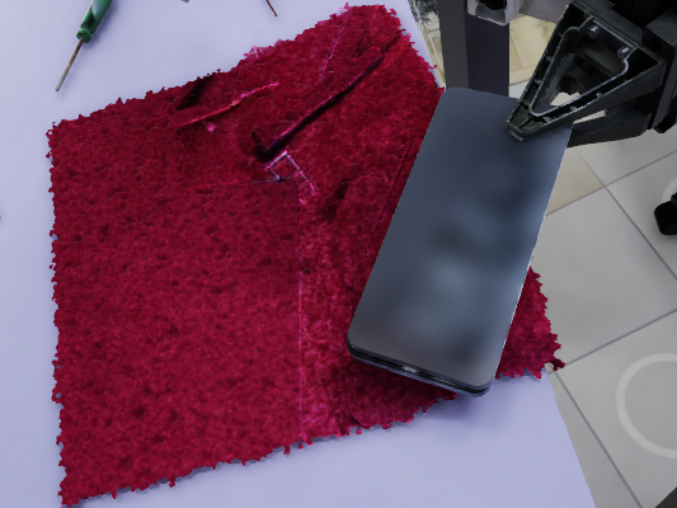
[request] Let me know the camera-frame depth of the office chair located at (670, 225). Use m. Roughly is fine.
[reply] 1.30
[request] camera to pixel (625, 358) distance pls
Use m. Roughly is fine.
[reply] 1.25
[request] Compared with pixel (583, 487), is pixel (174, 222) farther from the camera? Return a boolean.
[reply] true
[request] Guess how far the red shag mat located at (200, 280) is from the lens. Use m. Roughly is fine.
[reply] 0.44
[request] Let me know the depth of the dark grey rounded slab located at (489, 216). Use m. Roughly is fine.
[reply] 0.38
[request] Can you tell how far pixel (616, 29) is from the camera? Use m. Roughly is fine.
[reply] 0.39
